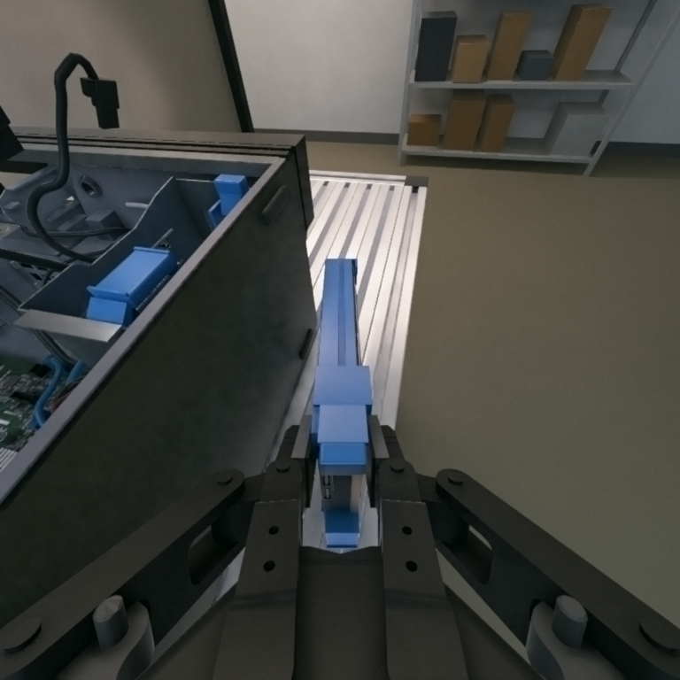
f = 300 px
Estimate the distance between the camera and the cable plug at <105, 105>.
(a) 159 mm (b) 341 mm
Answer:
a
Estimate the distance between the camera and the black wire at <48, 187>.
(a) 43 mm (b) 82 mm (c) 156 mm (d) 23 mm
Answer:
c
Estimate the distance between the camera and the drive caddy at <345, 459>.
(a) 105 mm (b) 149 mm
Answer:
a
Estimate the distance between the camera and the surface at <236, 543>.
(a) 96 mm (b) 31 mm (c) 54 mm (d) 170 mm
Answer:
a
